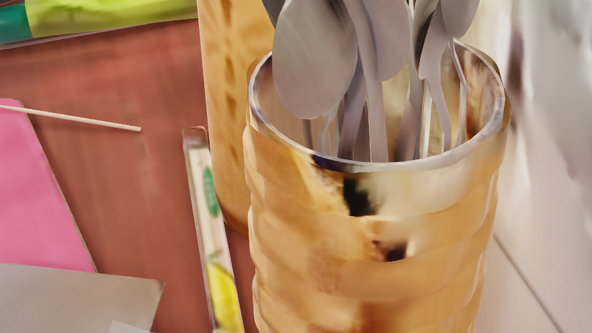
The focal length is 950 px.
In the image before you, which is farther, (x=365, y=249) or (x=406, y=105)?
(x=406, y=105)

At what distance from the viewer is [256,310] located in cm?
38.7

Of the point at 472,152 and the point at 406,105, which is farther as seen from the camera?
the point at 406,105

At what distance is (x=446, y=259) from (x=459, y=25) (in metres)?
0.089

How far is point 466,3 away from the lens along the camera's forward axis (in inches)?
10.37

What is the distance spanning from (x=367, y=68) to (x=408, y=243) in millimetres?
61

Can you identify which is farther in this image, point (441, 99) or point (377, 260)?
point (377, 260)

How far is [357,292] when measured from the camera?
1.073ft

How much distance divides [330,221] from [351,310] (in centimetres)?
4.1

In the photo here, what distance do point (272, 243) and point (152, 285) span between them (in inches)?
3.59

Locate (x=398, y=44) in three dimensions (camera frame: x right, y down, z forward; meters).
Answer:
(0.031, -0.037, 0.286)

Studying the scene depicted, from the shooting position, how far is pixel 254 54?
1.279 feet

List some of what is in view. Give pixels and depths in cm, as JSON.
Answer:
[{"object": "loose wooden skewer", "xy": [29, 112], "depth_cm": 53.4}, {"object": "spoons", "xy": [352, 17], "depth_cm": 28.3}]

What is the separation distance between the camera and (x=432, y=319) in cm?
34.4

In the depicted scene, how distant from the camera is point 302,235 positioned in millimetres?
320

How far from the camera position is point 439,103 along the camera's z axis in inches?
11.42

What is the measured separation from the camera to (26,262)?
0.443m

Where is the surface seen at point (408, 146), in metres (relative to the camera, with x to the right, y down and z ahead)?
(0.044, -0.008, 0.369)
